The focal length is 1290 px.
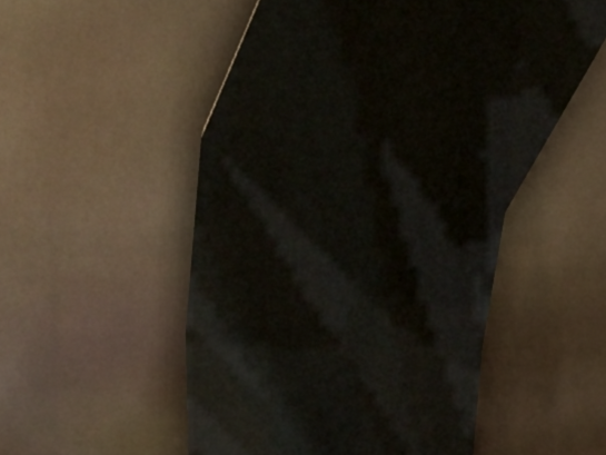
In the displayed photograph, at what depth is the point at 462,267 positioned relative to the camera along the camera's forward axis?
0.09 meters

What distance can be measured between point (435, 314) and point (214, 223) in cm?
1.7

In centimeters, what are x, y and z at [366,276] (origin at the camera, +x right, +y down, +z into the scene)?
(0.4, 0.3, 8.9)

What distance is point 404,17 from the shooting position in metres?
0.08

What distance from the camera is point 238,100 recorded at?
84mm

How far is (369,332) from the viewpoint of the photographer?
0.09m

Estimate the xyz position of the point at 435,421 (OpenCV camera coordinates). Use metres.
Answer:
(0.010, 0.014, 0.094)

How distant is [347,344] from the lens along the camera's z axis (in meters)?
0.09

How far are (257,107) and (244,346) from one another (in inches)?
0.71

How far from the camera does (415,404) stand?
3.69 inches

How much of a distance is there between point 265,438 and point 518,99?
31 millimetres

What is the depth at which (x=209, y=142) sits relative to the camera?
0.278 ft

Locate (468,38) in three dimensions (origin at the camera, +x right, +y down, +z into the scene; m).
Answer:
(0.010, -0.012, 0.082)

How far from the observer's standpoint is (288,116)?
8.4 centimetres

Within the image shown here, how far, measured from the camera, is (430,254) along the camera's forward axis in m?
0.09
